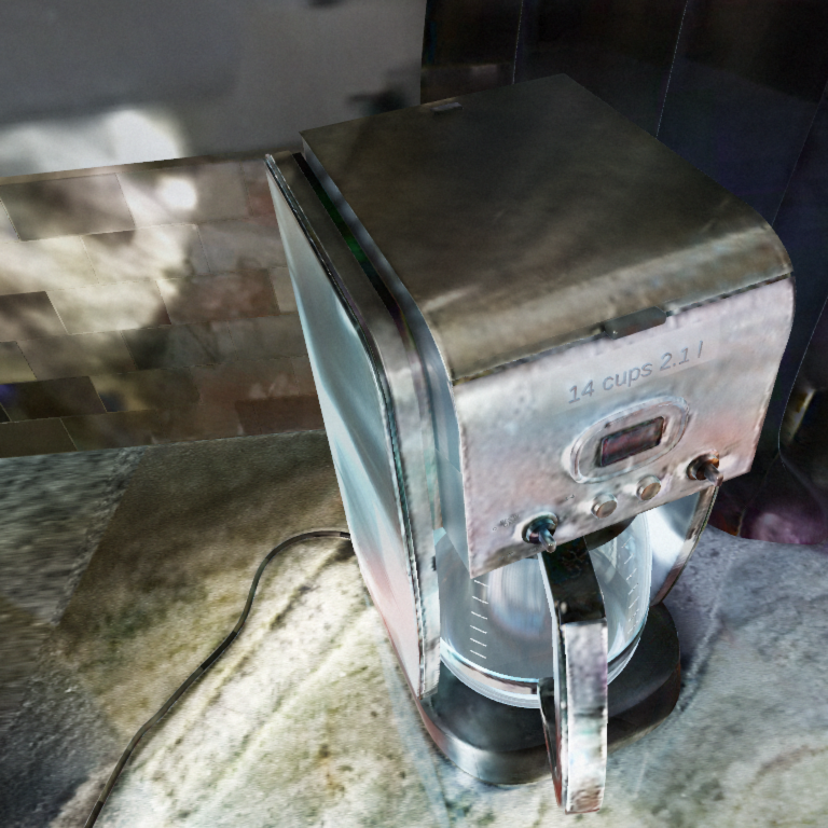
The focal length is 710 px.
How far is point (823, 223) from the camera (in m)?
0.51
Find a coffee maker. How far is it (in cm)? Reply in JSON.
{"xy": [620, 348], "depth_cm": 27.5}
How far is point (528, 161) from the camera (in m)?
0.34
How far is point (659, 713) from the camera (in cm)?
48.4
